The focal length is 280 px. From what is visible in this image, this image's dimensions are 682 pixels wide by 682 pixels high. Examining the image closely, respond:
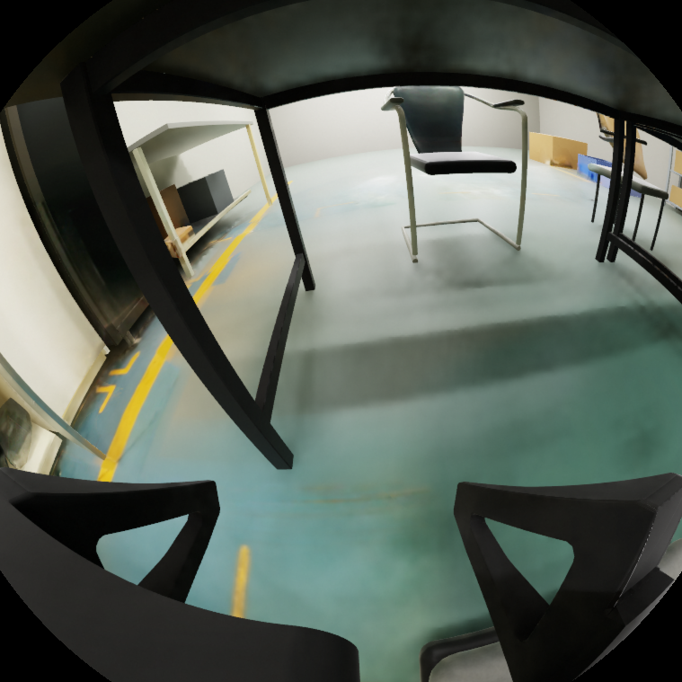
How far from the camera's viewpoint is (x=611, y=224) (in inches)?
30.96

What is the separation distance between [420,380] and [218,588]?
0.669 metres

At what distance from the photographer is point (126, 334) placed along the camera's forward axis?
1052 millimetres

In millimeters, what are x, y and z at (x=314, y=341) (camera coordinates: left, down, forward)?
(80, 0, 870)

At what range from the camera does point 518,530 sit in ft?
1.214

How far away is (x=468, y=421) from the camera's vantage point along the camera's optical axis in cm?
57.1

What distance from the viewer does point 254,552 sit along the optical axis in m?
0.434

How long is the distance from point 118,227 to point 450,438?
2.171 feet

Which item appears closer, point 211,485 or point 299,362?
point 211,485

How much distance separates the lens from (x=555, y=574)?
0.277 metres

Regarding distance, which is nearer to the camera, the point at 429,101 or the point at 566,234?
the point at 429,101

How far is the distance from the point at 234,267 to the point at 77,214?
0.900m

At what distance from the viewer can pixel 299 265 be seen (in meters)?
0.924

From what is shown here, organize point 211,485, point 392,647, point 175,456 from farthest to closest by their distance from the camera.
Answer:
1. point 175,456
2. point 392,647
3. point 211,485

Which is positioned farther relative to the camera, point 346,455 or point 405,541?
point 346,455

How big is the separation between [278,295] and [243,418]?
2.520ft

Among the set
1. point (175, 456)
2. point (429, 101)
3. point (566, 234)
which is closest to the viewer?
point (175, 456)

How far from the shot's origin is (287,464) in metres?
0.550

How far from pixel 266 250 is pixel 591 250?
182.0cm

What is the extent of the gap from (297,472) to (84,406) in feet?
3.449

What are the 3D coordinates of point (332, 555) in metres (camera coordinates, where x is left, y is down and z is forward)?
(0.017, 0.395, 0.417)

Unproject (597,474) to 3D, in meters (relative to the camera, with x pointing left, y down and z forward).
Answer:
(-0.550, 0.287, 0.381)

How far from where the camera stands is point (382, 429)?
605 mm
